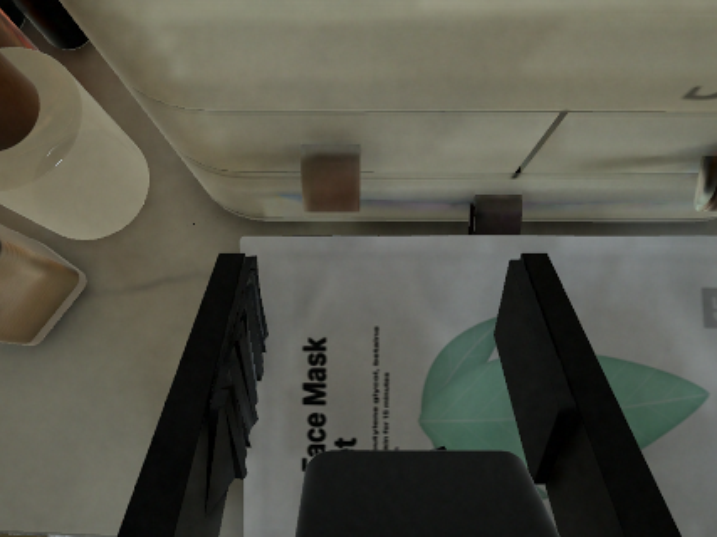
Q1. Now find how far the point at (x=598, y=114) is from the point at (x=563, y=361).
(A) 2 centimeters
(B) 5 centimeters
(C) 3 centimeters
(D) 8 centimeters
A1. D

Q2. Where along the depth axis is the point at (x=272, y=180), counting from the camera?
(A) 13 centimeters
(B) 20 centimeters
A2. B

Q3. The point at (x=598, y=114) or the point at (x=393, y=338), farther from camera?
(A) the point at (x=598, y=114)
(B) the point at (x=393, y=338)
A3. B

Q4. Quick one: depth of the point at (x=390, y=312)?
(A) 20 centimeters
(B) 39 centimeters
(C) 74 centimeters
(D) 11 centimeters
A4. A

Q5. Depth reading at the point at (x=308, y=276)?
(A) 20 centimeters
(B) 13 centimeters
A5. A

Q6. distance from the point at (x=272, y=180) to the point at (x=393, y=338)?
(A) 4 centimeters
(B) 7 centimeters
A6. B

